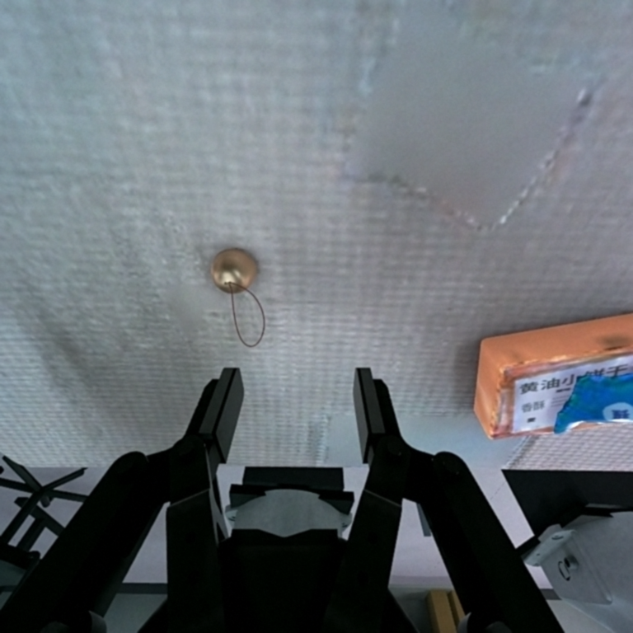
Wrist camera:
Input: left or right of the gripper, the blue wrapped snack packet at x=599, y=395? Reply in plain English.
Output: Right, no doubt.
Input: Please say distance from gripper finger tip until the small gold bell. Reply in plain English.
Output: The fingertips are 9.1 cm from the small gold bell.
Input: Is pixel x=494, y=417 sitting left or right of the fingertips? Reply in plain English.
Output: Right for pixel x=494, y=417.
